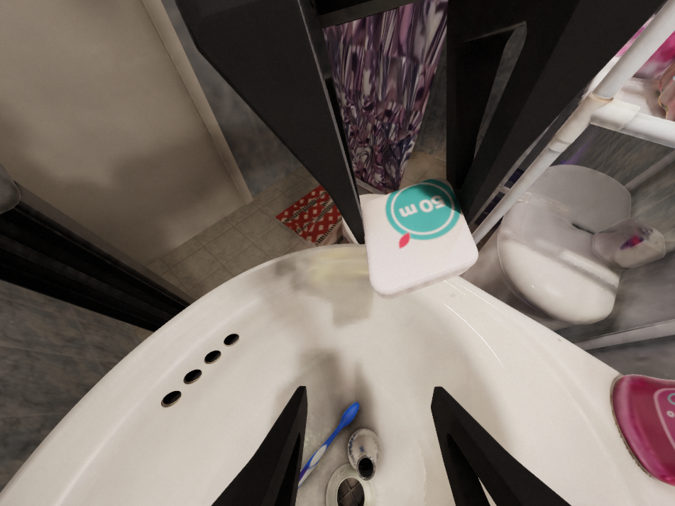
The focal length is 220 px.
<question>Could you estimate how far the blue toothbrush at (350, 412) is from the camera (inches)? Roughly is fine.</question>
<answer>11</answer>
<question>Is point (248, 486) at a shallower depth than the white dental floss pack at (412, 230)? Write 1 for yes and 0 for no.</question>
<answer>1</answer>
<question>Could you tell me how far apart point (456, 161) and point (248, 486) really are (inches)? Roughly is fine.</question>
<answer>5</answer>
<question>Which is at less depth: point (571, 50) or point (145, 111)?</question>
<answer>point (571, 50)</answer>
